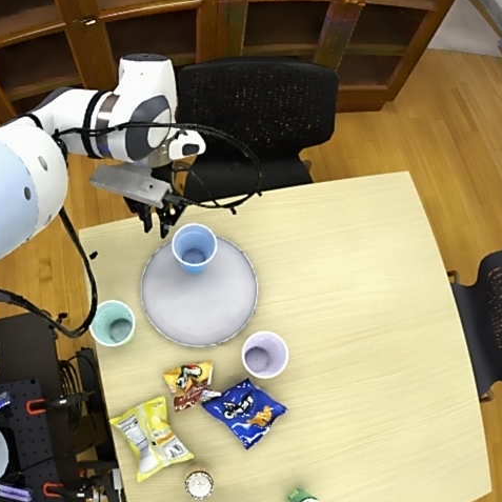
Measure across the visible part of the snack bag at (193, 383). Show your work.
Physical span ~ 9.0 cm
Opposite edges: (171, 391), (211, 378)
Span in the image = sqrt((211 - 171)**2 + (391 - 378)**2) = 42 px
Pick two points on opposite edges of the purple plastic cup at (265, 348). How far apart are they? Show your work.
Physical span ~ 9.4 cm
Opposite edges: (265, 331), (265, 377)
Span in the image = 377 - 331 = 46 px
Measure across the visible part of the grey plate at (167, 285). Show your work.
Physical span ~ 26.6 cm
Opposite edges: (141, 297), (257, 286)
Span in the image = sqrt((257 - 141)**2 + (297 - 286)**2) = 117 px
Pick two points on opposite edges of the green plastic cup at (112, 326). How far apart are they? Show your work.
Physical span ~ 9.6 cm
Opposite edges: (112, 299), (112, 345)
Span in the image = 345 - 299 = 46 px
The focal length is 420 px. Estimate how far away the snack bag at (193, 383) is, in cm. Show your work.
Distance from the camera = focal length * physical span / span in the image = 420 * 9.0 / 42 = 90.0 cm
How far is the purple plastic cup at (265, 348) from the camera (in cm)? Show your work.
Distance from the camera = focal length * physical span / span in the image = 420 * 9.4 / 46 = 85.8 cm
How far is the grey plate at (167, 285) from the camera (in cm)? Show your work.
Distance from the camera = focal length * physical span / span in the image = 420 * 26.6 / 117 = 95.5 cm
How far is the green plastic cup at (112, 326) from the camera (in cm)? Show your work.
Distance from the camera = focal length * physical span / span in the image = 420 * 9.6 / 46 = 87.7 cm
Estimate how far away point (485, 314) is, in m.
1.148
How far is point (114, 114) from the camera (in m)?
0.496
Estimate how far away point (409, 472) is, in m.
0.854
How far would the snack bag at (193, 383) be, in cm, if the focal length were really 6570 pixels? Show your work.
Distance from the camera = focal length * physical span / span in the image = 6570 * 9.0 / 42 = 1407.9 cm
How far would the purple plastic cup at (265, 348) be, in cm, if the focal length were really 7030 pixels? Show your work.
Distance from the camera = focal length * physical span / span in the image = 7030 * 9.4 / 46 = 1436.6 cm
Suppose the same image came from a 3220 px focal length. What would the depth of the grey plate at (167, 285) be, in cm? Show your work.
Distance from the camera = focal length * physical span / span in the image = 3220 * 26.6 / 117 = 732.1 cm
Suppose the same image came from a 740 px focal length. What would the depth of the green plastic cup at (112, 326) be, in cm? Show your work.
Distance from the camera = focal length * physical span / span in the image = 740 * 9.6 / 46 = 154.4 cm
